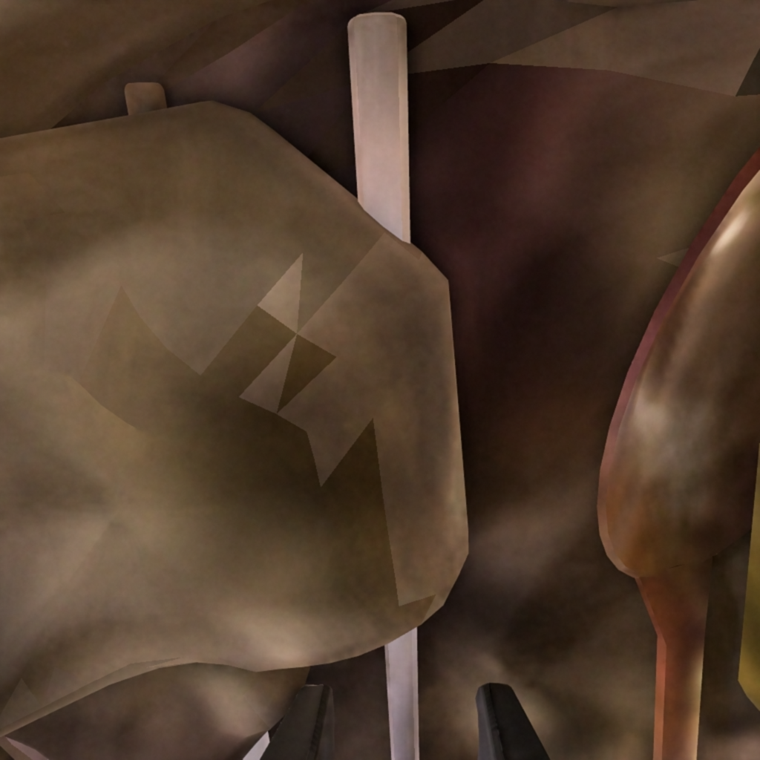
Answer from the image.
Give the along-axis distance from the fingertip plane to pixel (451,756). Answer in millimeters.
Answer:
8 mm
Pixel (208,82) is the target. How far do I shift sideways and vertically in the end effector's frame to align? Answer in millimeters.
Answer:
left: 23 mm, up: 92 mm
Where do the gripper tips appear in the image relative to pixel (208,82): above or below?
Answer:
below
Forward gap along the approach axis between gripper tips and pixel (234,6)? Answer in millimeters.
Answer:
9 mm
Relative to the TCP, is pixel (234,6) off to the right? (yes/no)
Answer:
no
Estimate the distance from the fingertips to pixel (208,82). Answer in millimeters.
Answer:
95 mm
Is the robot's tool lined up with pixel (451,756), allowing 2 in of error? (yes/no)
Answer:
yes
